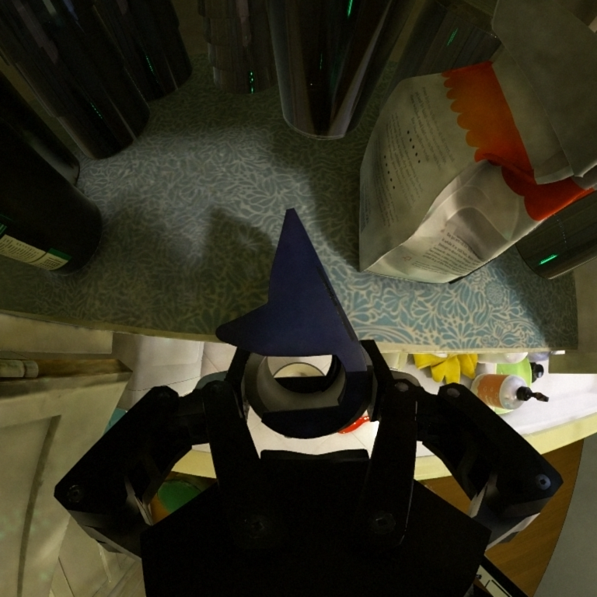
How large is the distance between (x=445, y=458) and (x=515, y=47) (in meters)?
0.165

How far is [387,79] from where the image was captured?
0.789ft

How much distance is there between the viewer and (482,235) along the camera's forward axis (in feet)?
0.407

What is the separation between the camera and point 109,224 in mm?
203

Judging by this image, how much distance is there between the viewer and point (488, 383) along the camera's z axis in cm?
48.6

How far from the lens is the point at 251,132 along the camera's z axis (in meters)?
0.220

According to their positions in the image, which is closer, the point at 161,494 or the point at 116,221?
the point at 116,221

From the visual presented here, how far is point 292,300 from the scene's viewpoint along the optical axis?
0.365 feet

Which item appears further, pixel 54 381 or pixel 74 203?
pixel 74 203

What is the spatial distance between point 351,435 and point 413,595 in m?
0.535

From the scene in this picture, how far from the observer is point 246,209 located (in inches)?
8.17

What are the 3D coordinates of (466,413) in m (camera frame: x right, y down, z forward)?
(0.055, 0.038, 0.082)

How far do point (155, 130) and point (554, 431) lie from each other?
39.30 inches

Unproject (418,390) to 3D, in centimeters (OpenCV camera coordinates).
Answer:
(4.6, 3.6, 10.5)

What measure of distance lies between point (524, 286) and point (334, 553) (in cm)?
25.3

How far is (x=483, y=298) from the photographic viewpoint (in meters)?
0.201

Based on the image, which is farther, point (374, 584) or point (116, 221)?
point (116, 221)
